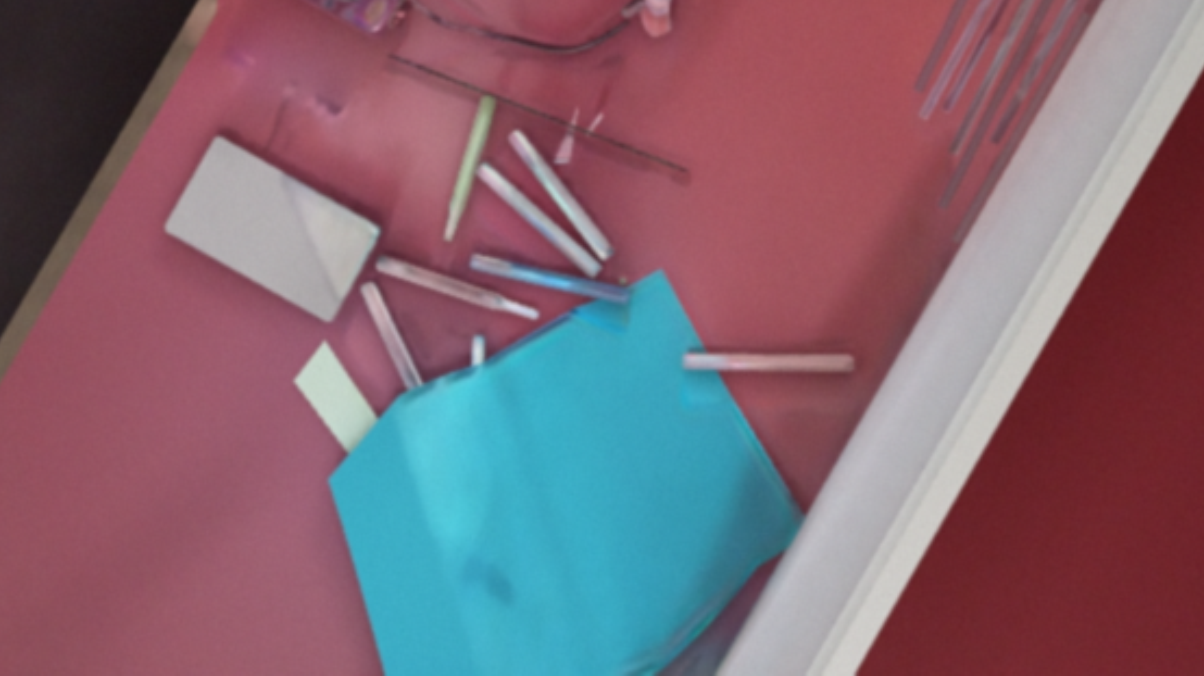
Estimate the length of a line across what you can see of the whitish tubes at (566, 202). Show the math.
Physical size ≈ 11.8 cm
Edge pixels: (512, 132), (608, 256)
Size in the image = sqrt((608 - 512)^2 + (256 - 132)^2) = 157 px
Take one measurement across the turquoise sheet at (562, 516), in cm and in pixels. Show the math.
Physical size ≈ 31.5 cm
Edge pixels: (367, 614), (747, 424)
Size in the image = sqrt((747 - 367)^2 + (614 - 424)^2) = 425 px
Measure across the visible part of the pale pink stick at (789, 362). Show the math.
Physical size ≈ 12.6 cm
Edge pixels: (682, 362), (853, 362)
Size in the image = 853 - 682 = 171 px
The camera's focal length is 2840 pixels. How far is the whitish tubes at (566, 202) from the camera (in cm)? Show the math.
Depth = focal length * physical size / size in the image = 2840 * 11.8 / 157 = 213.5 cm
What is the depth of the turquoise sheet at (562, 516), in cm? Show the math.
Depth = focal length * physical size / size in the image = 2840 * 31.5 / 425 = 210.5 cm
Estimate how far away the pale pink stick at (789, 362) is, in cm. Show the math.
Depth = focal length * physical size / size in the image = 2840 * 12.6 / 171 = 209.3 cm
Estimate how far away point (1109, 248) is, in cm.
210.1
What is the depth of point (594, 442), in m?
2.117
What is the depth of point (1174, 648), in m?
2.077
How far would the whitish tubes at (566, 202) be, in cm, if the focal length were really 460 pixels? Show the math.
Depth = focal length * physical size / size in the image = 460 * 11.8 / 157 = 34.6 cm
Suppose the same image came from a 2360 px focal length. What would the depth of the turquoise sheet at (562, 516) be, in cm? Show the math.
Depth = focal length * physical size / size in the image = 2360 * 31.5 / 425 = 174.9 cm
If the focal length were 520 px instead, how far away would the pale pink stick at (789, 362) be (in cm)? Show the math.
Depth = focal length * physical size / size in the image = 520 * 12.6 / 171 = 38.3 cm
